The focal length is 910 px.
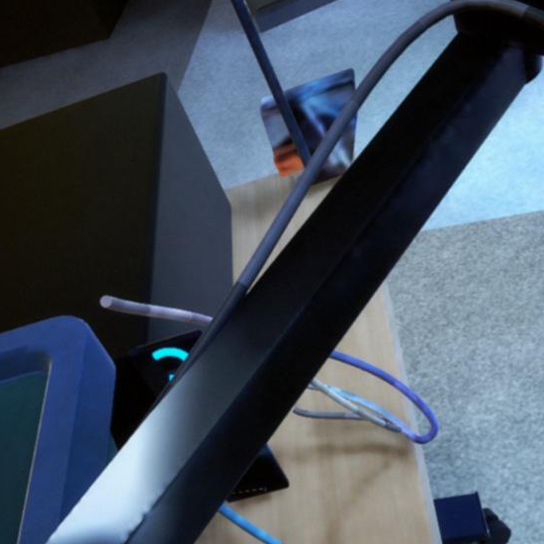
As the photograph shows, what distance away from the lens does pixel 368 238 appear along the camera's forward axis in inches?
10.50

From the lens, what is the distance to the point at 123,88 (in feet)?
2.631

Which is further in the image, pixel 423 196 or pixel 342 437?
pixel 342 437

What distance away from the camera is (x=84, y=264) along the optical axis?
0.623 m

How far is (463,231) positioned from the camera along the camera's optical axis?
181.4 cm

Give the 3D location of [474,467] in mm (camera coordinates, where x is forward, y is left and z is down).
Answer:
(1406, -316, 305)

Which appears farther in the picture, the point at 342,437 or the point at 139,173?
the point at 139,173

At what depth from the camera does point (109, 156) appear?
72.1 centimetres

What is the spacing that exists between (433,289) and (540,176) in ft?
1.172

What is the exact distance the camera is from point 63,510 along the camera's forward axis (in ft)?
1.179

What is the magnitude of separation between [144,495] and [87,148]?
0.556 meters

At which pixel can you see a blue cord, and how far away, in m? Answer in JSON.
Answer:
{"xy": [351, 359], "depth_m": 0.534}

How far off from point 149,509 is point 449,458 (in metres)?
1.278

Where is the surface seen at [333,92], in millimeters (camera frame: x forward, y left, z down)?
(804, -54, -157)

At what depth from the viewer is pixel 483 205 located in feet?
6.086

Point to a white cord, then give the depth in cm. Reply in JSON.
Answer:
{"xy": [330, 395], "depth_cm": 52.8}

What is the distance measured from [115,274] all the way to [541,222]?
51.86 inches

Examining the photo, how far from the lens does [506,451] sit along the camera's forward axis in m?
1.407

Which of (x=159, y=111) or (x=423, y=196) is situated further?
(x=159, y=111)
